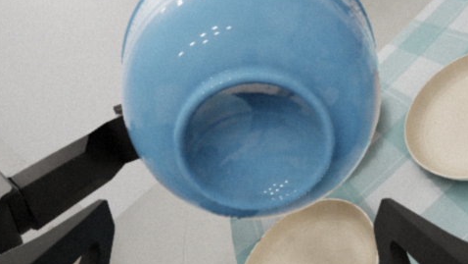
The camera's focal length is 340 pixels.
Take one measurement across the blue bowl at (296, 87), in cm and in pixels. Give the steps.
True size ≈ 12.2 cm
Edges: (120, 79), (380, 79)
Size in pixels = 380 - 120 = 260 px
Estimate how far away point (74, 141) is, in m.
0.49
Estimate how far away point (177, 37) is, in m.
0.14
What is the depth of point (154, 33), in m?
0.14
